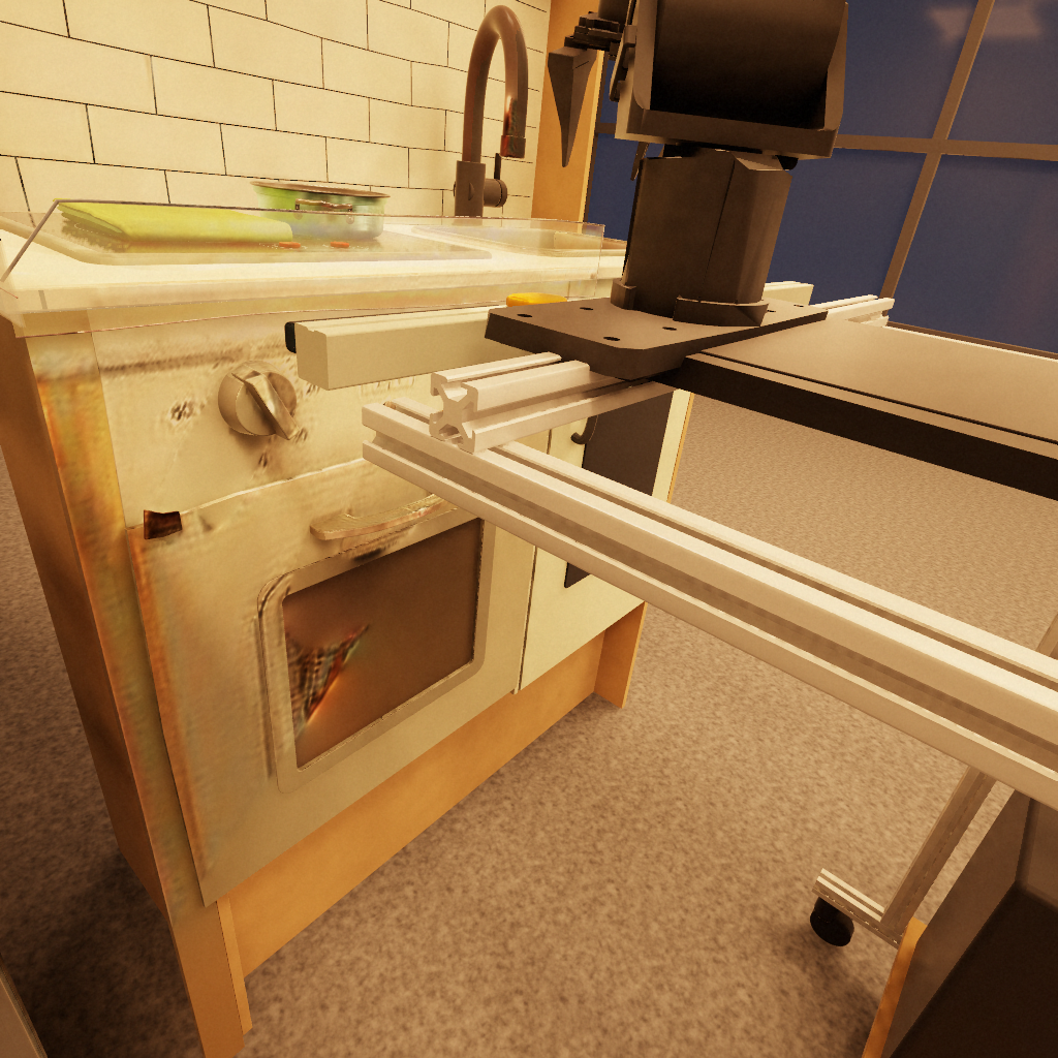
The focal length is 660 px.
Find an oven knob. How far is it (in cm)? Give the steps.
Position in the image: (245, 401)
Opposite edges: (218, 400), (296, 400)
Apparent size = 296 - 218 = 78 px
Actual size ≈ 3.9 cm
Distance from the camera = focal length × actual size / apparent size = 660 × 3.9 / 78 = 33.0 cm
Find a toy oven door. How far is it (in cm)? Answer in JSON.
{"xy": [287, 614], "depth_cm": 43.0}
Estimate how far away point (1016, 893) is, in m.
0.40
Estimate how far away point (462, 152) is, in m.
0.70
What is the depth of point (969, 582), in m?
1.48
